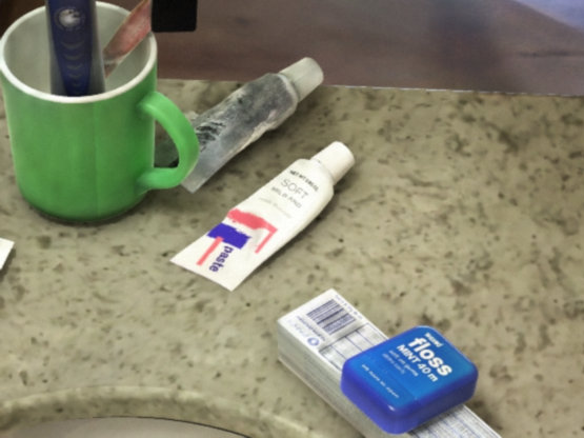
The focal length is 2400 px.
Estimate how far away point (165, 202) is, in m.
1.20
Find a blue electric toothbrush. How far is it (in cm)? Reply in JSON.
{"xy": [78, 36], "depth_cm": 111.7}
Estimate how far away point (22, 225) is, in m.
1.19
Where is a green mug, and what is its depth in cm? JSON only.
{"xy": [96, 136], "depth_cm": 114.5}
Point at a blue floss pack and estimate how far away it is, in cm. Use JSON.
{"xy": [397, 389], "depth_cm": 105.0}
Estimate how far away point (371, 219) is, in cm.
119.7
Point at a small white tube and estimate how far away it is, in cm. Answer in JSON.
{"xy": [210, 257], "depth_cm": 117.0}
